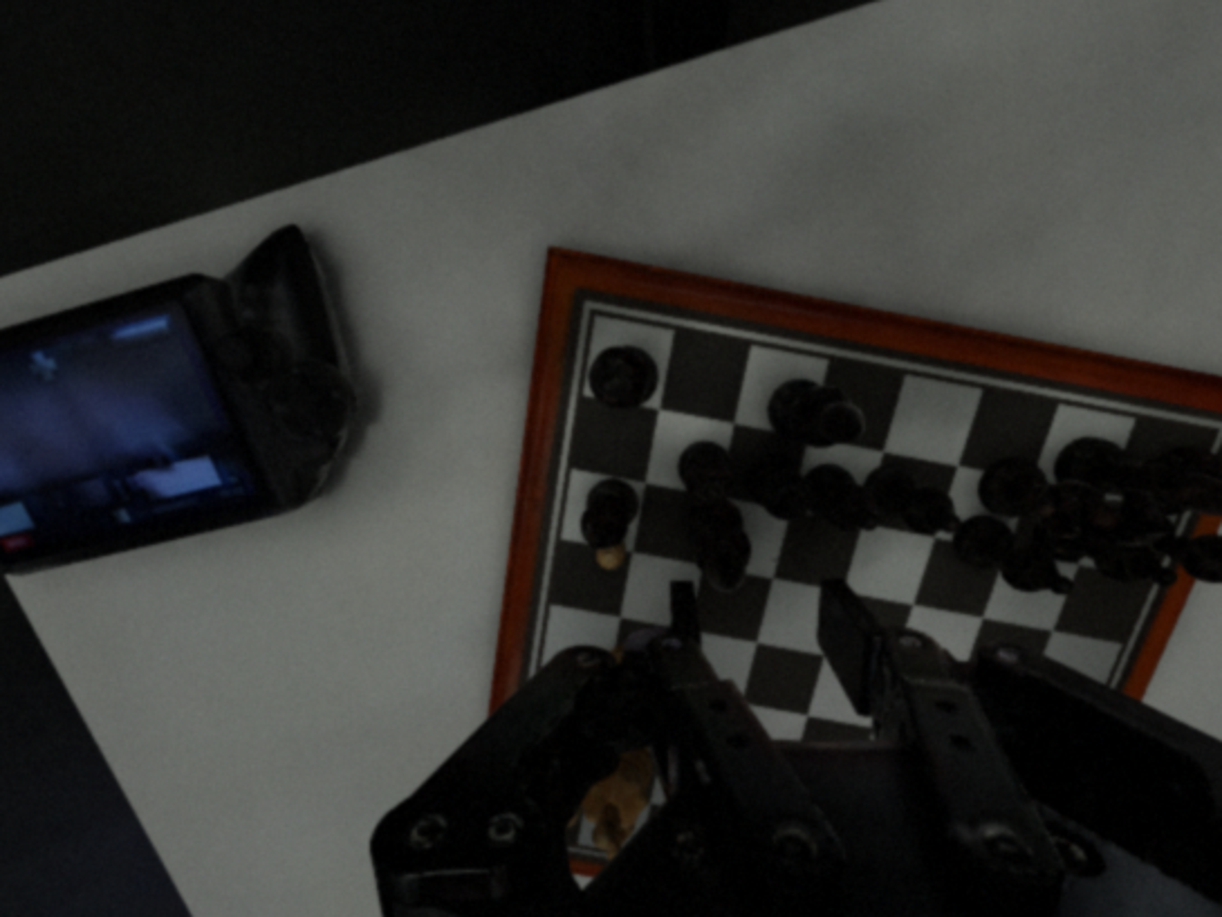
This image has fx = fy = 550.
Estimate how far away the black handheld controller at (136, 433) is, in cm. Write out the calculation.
Real span ≈ 11.9 cm
Edge pixels: (91, 303), (174, 540)
Apparent span = √((174 − 91)² + (540 − 303)²) = 251 px
Depth = focal length × real span ÷ apparent span = 550 × 11.9 ÷ 251 = 26.1 cm
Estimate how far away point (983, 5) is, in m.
0.25
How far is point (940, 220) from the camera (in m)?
0.27
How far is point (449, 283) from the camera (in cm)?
28.6
